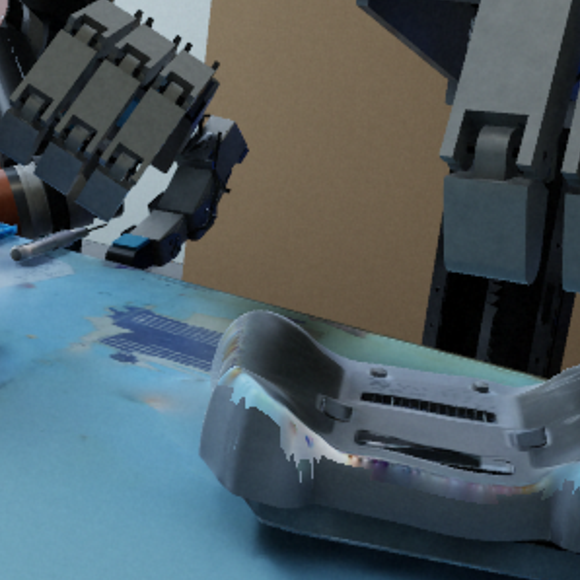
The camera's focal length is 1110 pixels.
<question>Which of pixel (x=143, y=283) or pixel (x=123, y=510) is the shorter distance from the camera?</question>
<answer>pixel (x=123, y=510)</answer>
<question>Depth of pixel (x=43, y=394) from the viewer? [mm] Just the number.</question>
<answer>473</answer>
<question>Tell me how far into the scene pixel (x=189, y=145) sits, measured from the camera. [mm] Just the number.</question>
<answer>814</answer>
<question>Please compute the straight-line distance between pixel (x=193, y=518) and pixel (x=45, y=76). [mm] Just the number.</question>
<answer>352</answer>
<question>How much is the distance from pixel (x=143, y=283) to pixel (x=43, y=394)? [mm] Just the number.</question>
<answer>173</answer>
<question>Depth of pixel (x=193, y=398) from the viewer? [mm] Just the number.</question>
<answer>492</answer>
